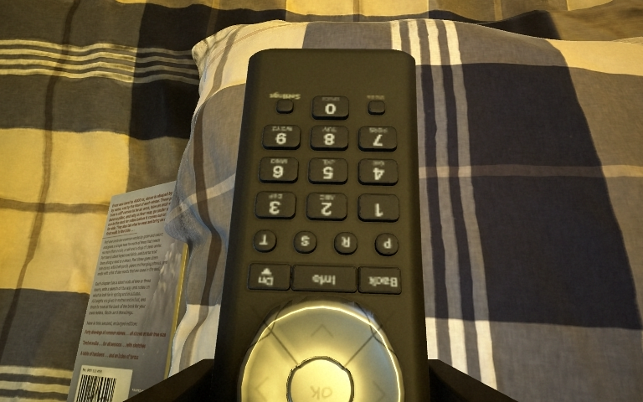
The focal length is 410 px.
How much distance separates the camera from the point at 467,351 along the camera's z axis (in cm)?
17.5

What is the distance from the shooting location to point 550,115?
8.68 inches

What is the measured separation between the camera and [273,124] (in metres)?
0.110

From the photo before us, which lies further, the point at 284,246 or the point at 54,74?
the point at 54,74

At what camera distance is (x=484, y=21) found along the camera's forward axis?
424 millimetres

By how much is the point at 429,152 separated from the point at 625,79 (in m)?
0.127

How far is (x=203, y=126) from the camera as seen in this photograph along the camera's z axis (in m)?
0.269

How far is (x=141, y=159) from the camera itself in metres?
0.384

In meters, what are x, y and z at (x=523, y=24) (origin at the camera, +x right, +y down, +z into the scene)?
(0.196, -0.171, 0.394)

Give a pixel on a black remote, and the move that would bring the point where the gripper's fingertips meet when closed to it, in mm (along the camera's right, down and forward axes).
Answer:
(313, 296), offset (0, -23, -10)

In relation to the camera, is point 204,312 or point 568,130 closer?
point 568,130

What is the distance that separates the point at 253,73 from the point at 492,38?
7.74 inches

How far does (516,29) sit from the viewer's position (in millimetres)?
392

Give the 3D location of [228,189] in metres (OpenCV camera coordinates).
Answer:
(-0.056, -0.007, 0.246)

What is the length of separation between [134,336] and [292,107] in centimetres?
24.9

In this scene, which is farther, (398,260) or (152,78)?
(152,78)

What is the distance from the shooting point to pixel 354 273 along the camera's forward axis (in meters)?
0.093

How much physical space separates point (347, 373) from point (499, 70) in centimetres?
21.3
